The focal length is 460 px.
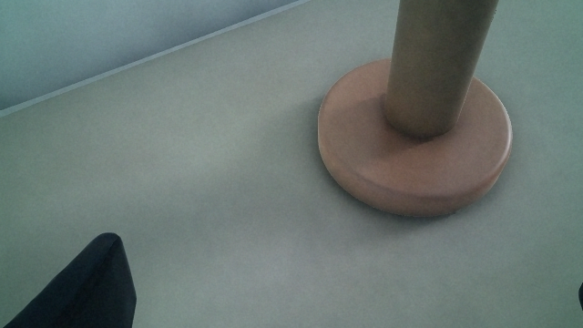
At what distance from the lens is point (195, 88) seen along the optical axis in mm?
370

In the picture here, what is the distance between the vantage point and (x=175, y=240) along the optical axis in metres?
0.290

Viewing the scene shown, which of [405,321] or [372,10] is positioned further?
[372,10]

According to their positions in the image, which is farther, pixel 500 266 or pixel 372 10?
pixel 372 10

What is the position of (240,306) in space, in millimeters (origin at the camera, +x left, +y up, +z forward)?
(29, -81, 263)

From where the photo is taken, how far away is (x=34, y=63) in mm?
350

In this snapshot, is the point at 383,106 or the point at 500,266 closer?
the point at 500,266

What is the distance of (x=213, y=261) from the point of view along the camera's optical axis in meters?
0.280

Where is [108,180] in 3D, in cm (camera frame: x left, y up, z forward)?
(12.6, -1.2, 32.0)

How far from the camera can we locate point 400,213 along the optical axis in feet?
0.952

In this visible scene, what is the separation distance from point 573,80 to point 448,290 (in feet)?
0.676

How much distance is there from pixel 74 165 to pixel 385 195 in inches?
8.60

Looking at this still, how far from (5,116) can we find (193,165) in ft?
0.539

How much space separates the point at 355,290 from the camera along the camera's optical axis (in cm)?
26.5

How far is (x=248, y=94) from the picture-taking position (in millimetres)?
363

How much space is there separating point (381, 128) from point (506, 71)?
132mm

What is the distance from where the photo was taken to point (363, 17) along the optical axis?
16.22 inches
